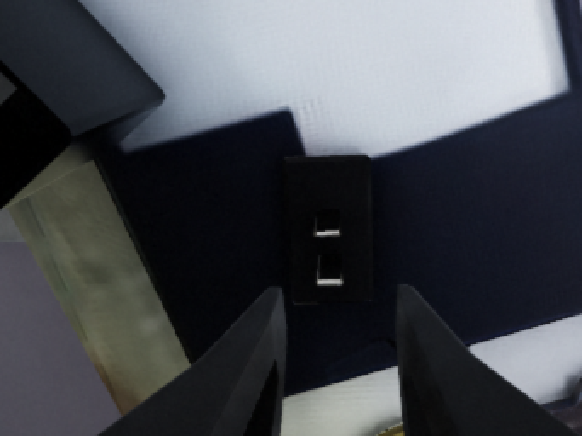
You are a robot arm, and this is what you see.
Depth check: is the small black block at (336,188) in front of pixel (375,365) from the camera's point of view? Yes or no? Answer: yes
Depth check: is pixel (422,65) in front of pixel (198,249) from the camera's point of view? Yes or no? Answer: yes
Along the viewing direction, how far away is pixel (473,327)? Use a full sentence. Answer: The depth of pixel (473,327) is 15.9 centimetres.
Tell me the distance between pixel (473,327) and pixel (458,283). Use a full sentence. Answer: The vector from pixel (473,327) to pixel (458,283) has a length of 1.6 centimetres.
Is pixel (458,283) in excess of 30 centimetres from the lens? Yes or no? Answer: no
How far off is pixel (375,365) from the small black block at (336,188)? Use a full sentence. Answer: Pixel (375,365) lies at a distance from the small black block at (336,188) of about 6.0 centimetres.
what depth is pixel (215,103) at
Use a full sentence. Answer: Pixel (215,103) lies at roughly 14.2 centimetres from the camera.
